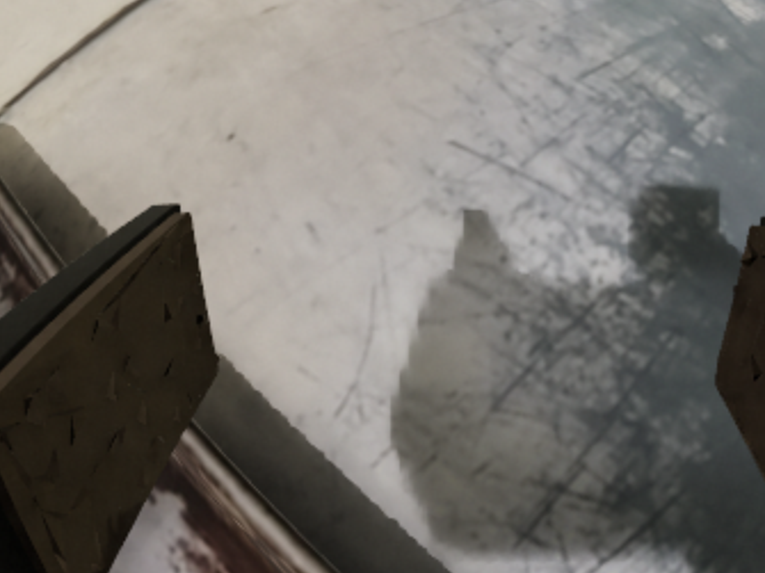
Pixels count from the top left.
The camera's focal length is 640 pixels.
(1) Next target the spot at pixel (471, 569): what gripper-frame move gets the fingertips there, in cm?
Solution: 0.3 cm to the right, 11.3 cm down and 4.9 cm forward
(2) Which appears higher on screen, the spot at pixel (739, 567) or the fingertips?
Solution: the fingertips
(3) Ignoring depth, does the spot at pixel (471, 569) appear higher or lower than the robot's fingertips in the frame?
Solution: lower
